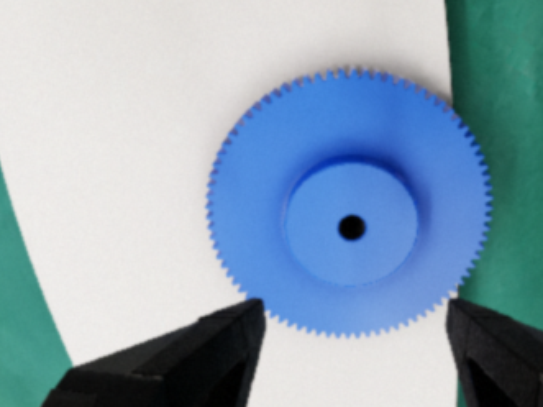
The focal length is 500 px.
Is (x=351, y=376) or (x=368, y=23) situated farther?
(x=351, y=376)

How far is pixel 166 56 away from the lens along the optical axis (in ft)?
0.67

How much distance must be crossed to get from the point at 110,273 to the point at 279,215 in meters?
0.10

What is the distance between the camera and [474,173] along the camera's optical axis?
191 millimetres

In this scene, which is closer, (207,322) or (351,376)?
(207,322)

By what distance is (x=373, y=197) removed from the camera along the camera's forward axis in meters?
0.19

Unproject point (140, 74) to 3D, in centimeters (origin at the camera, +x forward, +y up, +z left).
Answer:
(20.7, 5.5, 5.7)

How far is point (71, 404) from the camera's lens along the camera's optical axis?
0.08 metres

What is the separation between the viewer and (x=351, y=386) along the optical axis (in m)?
0.25

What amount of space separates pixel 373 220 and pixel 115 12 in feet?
0.46

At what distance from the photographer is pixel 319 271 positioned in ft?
0.66

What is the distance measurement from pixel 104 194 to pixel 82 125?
0.03m

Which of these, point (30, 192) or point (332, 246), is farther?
point (30, 192)

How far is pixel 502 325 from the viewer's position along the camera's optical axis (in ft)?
0.38

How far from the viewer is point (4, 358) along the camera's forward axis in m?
0.29

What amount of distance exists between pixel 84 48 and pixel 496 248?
218mm

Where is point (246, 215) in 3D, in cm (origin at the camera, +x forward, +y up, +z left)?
(20.7, -0.5, 1.0)

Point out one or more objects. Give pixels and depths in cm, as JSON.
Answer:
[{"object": "small blue gear", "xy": [327, 202], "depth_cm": 19.1}]
